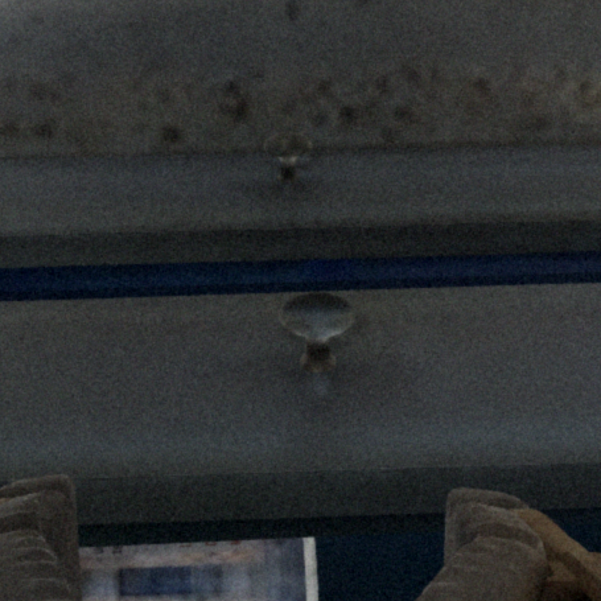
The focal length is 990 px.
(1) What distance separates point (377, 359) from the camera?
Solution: 0.387 metres
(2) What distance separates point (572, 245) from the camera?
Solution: 0.540 metres
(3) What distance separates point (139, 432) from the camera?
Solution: 0.340 metres
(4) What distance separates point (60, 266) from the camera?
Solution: 0.533 metres
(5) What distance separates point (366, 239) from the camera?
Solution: 0.534 metres
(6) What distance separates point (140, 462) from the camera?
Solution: 0.322 metres
